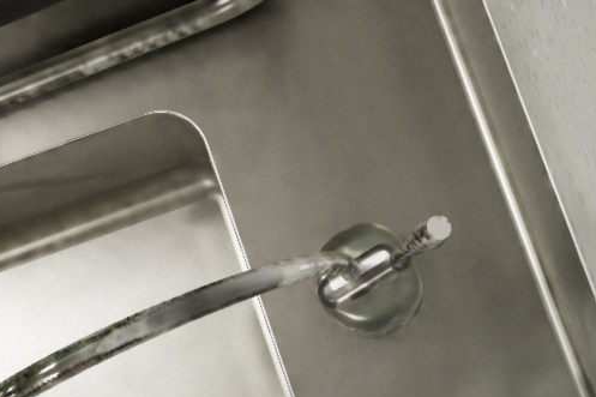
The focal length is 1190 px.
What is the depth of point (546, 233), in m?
0.536
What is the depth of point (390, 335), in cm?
57.7
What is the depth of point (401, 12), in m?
0.596
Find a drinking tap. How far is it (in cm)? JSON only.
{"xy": [355, 283], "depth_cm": 49.5}
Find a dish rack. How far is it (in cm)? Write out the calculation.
Position in the image: (134, 36)
Opposite edges: (98, 39), (109, 67)
Apparent size = √((109 - 98)² + (67 - 39)²) = 30 px
True size ≈ 1.4 cm
Distance = focal length × true size / apparent size = 1190 × 1.4 / 30 = 55.5 cm
